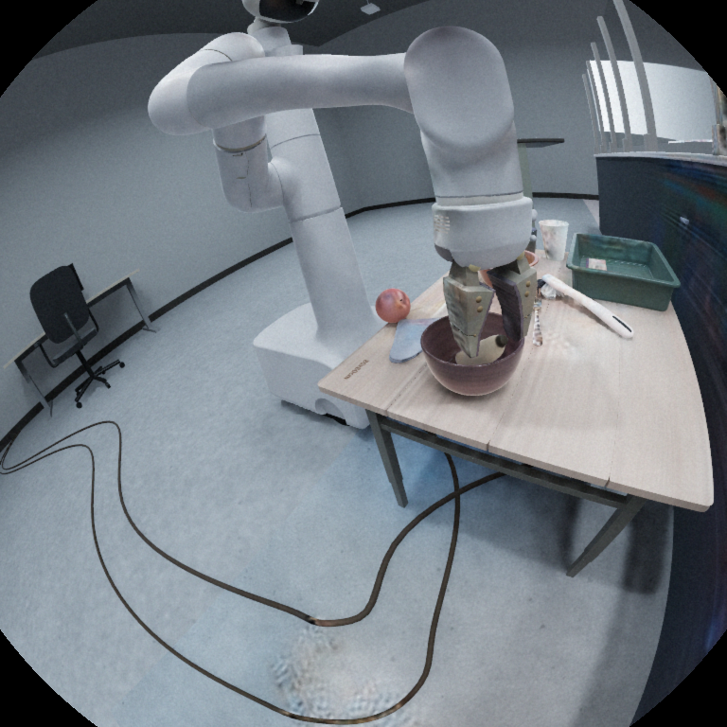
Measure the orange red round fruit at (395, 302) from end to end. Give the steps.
Physical span ~ 7.0 cm
Opposite edges: (380, 318), (405, 293)
Span in the image = sqrt((405 - 380)**2 + (318 - 293)**2) = 35 px
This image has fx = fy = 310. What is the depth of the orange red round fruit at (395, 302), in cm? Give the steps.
Distance from the camera = focal length * physical span / span in the image = 310 * 7.0 / 35 = 62.0 cm
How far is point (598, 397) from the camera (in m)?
0.333
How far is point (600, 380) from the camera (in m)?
0.354
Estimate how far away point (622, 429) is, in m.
0.280
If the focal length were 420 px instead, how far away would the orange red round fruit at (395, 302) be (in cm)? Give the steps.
Distance from the camera = focal length * physical span / span in the image = 420 * 7.0 / 35 = 84.0 cm
